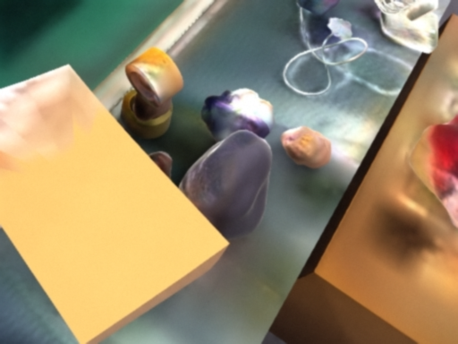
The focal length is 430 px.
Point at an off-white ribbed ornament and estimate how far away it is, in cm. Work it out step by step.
Pixel: (422, 29)
Endpoints: (379, 26), (438, 26)
Size in pixels = 438 - 379 = 59 px
Real size ≈ 12.7 cm
Distance = focal length * real size / size in pixels = 430 * 12.7 / 59 = 92.6 cm
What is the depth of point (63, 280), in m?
0.343
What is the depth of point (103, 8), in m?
0.801
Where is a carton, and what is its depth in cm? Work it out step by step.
Pixel: (115, 215)
Endpoints: (14, 84), (160, 302)
Size in pixels = sqrt((160 - 14)^2 + (302 - 84)^2) = 262 px
Real size ≈ 24.2 cm
Distance = focal length * real size / size in pixels = 430 * 24.2 / 262 = 39.7 cm
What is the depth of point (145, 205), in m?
0.378
